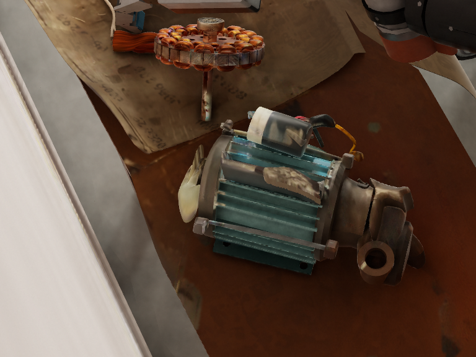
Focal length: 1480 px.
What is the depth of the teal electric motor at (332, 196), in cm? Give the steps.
Real size: about 25.4 cm
Opposite edges: (185, 174), (412, 208)
Size in the image = sqrt((412 - 185)^2 + (208 - 174)^2) = 230 px
Depth = focal length * real size / size in the image = 1480 * 25.4 / 230 = 163.4 cm
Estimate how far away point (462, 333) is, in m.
1.680
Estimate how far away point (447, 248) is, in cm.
171.5
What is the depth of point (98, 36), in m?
1.830
